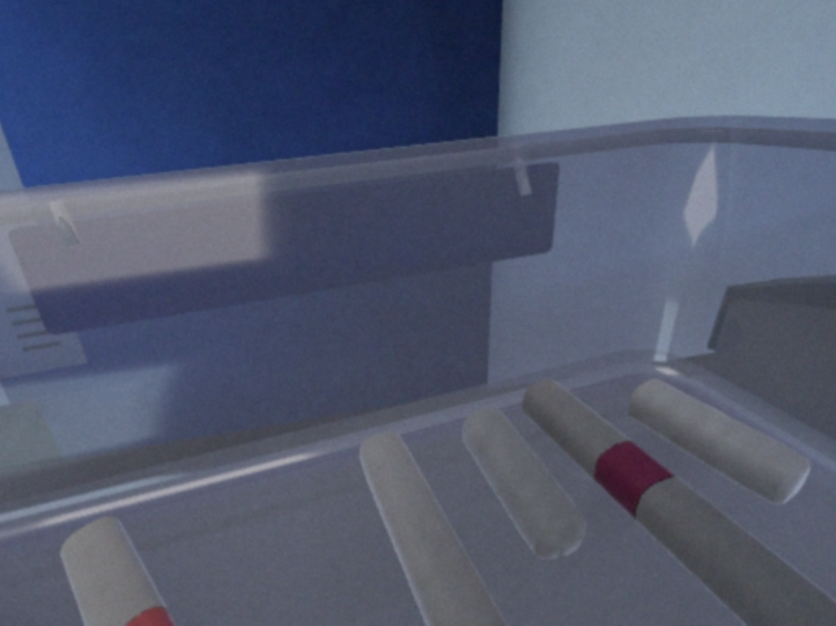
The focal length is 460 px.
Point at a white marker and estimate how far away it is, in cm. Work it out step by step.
Location: (605, 449)
Opposite edges: (665, 548), (704, 497)
Apparent span = sqrt((704 - 665)**2 + (548 - 497)**2) = 64 px
True span ~ 1.4 cm
Distance from the camera = focal length * true span / apparent span = 460 * 1.4 / 64 = 10.1 cm
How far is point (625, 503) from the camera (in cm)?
10.5
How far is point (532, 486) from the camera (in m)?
0.102
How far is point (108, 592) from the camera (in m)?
0.087
